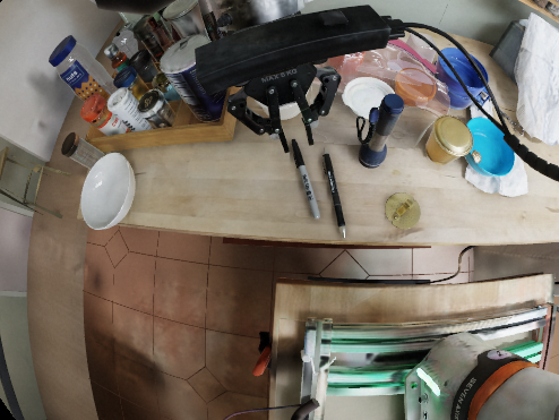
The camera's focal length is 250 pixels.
Work out whether the white bag at (x=552, y=91) or pixel (x=432, y=250) is the more distant one.
(1) the white bag at (x=552, y=91) (2) pixel (x=432, y=250)
Answer: 2
Order the white bowl at (x=105, y=211) and pixel (x=173, y=274) by distance to the camera: which is closest?
(1) pixel (x=173, y=274) (2) the white bowl at (x=105, y=211)
Answer: 2
Can you measure the white bag at (x=552, y=91) to pixel (x=123, y=275)?
(1) 204.6 cm (2) 460.6 cm (3) 136.4 cm (4) 307.0 cm
Answer: 1
